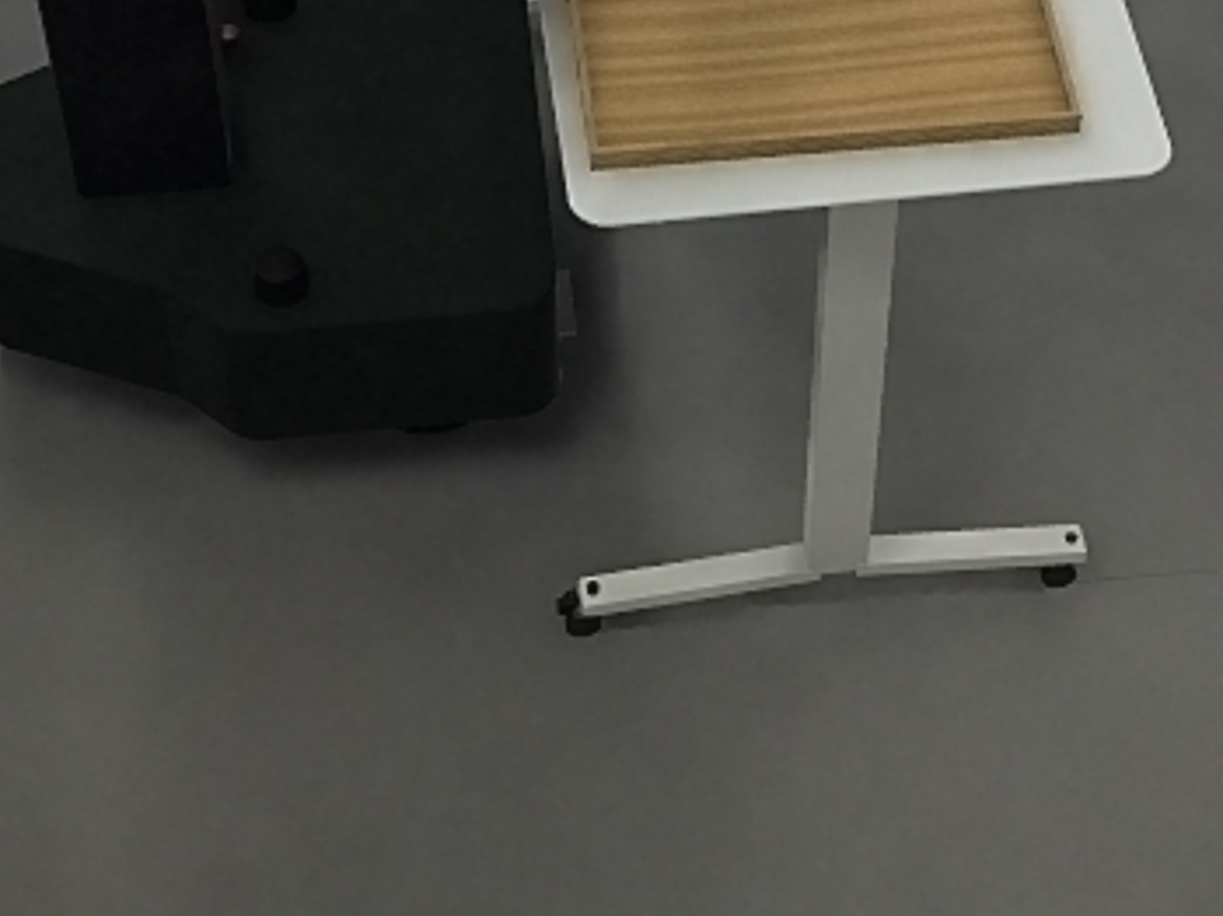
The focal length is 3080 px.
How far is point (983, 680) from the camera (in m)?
3.596
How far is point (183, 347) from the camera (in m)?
3.585
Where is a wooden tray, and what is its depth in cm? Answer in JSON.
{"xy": [634, 50], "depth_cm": 312.2}
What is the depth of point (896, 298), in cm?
398.4
